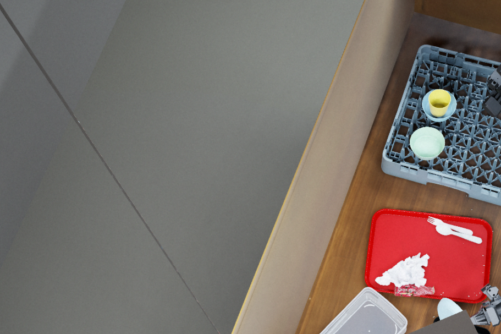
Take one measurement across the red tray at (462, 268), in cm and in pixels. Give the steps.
Real span ≈ 41.4 cm
Edges: (368, 248), (490, 262)
Span in pixels = √((490 − 368)² + (262 − 248)²) = 123 px
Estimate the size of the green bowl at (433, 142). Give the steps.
Real span ≈ 11.6 cm
Edges: (415, 131), (438, 154)
Span in pixels = √((438 − 415)² + (154 − 131)²) = 33 px
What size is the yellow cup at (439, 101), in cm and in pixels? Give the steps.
Real span ≈ 9.8 cm
Edges: (439, 89), (439, 116)
Span in pixels = 116 − 89 = 27 px
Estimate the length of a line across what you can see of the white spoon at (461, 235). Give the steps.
Real span ≈ 15.9 cm
Edges: (436, 227), (481, 242)
Span in pixels = √((481 − 436)² + (242 − 227)²) = 47 px
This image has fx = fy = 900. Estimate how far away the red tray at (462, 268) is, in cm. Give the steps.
Depth = focal length × real span / span in pixels = 900 × 41.4 / 123 = 302.9 cm
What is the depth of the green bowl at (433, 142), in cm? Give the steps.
Depth = focal length × real span / span in pixels = 900 × 11.6 / 33 = 316.4 cm
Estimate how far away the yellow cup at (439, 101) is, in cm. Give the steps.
Depth = focal length × real span / span in pixels = 900 × 9.8 / 27 = 326.7 cm
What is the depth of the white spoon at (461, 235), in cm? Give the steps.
Depth = focal length × real span / span in pixels = 900 × 15.9 / 47 = 304.5 cm
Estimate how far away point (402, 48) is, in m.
3.43
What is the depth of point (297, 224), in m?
2.58
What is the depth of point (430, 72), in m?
3.34
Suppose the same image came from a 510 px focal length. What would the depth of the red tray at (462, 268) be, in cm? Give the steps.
Depth = focal length × real span / span in pixels = 510 × 41.4 / 123 = 171.7 cm
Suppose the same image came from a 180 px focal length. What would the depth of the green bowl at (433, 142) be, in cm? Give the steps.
Depth = focal length × real span / span in pixels = 180 × 11.6 / 33 = 63.3 cm
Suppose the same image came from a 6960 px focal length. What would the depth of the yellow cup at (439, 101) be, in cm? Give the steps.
Depth = focal length × real span / span in pixels = 6960 × 9.8 / 27 = 2526.2 cm
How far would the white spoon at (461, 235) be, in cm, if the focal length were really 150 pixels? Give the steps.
Depth = focal length × real span / span in pixels = 150 × 15.9 / 47 = 50.7 cm
